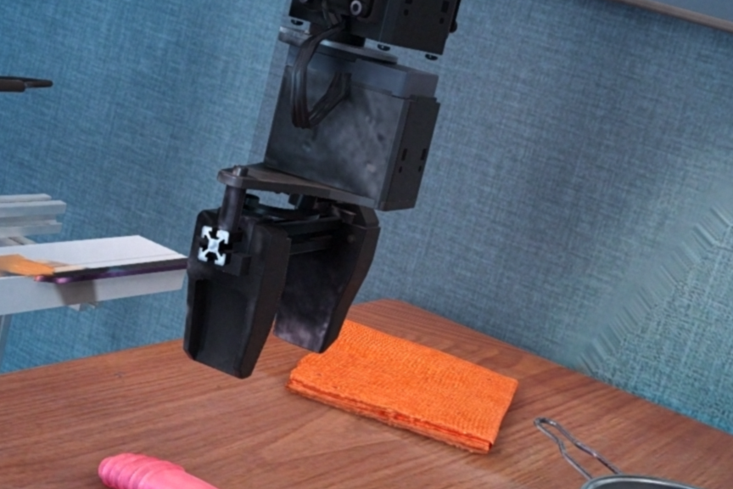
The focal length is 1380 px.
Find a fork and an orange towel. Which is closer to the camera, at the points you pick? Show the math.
Fork: pixel (129, 467), depth ≈ 49.3 cm
Orange towel: pixel (405, 400), depth ≈ 66.8 cm
Compare the depths: 49.3 < 66.8
Closer: fork
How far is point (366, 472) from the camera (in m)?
0.585
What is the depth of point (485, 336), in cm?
84.6
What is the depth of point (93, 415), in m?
0.567
